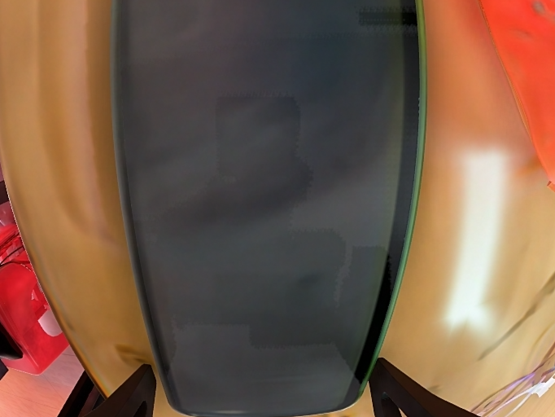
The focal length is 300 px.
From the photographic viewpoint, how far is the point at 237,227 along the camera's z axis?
70mm

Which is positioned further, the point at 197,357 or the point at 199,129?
the point at 197,357

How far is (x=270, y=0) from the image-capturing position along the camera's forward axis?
5.2cm

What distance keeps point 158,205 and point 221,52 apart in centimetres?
3.8

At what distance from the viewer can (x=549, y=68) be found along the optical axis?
47 mm

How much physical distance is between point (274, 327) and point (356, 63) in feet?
0.239

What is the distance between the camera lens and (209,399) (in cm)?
9.4

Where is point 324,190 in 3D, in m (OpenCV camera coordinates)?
(0.011, -0.004, 0.069)

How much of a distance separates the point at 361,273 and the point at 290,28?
2.52 inches

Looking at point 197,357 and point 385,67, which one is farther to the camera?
point 197,357

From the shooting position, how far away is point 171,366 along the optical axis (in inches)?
3.37

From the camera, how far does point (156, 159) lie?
2.44 inches

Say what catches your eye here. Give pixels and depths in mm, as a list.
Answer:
- phone [284,212]: 70 mm

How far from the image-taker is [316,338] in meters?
0.086

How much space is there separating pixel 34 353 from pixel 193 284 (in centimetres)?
75.1

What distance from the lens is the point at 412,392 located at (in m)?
0.081

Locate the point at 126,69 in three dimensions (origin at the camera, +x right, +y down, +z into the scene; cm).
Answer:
(-3.3, -3.0, 5.4)

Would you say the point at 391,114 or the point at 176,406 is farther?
the point at 176,406
